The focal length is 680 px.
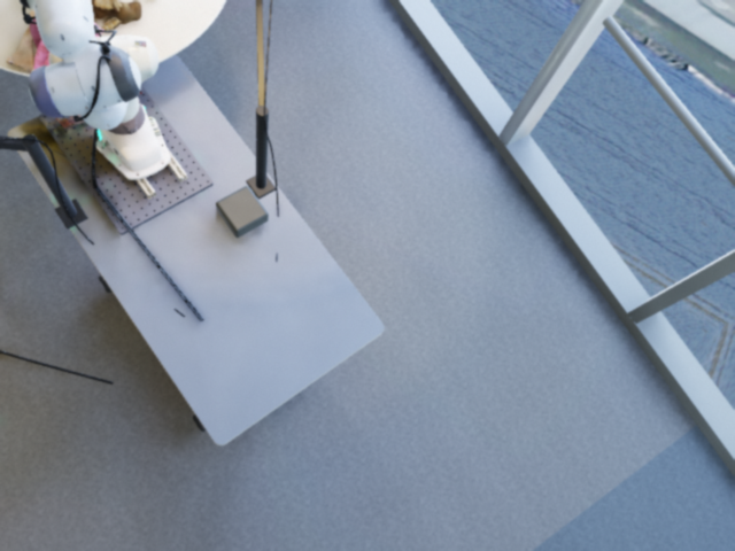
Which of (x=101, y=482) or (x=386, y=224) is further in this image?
(x=386, y=224)

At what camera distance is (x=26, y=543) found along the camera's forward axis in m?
2.423

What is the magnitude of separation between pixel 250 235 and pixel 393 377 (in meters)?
1.093

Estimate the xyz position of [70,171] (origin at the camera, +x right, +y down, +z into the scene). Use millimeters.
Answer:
(-860, -301, 1981)

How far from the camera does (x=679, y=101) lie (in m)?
2.346

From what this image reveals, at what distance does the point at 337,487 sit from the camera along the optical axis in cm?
265.5

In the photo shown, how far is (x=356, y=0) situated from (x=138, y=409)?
88.74 inches

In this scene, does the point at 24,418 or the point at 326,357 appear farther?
the point at 24,418

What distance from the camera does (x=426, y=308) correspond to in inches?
116.92

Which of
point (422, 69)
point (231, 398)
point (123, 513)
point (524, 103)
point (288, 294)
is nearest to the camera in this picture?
point (231, 398)

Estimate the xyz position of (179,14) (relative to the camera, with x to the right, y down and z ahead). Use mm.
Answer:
(-545, -758, 1985)

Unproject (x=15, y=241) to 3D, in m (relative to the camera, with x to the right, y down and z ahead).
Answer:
(-1.433, -0.138, 2.786)

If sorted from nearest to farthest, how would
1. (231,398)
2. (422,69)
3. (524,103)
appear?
(231,398) → (524,103) → (422,69)

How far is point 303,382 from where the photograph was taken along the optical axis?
1871 millimetres

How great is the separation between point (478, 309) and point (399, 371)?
46.1cm

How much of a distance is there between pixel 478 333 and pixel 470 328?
4.0 cm

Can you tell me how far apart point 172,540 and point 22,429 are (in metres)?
0.696

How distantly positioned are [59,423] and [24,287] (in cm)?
56.8

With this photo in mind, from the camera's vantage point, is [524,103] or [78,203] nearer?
[78,203]

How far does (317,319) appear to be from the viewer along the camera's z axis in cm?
194.2

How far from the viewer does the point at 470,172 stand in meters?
3.241

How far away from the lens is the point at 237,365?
185.9 cm

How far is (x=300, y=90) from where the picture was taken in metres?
3.250
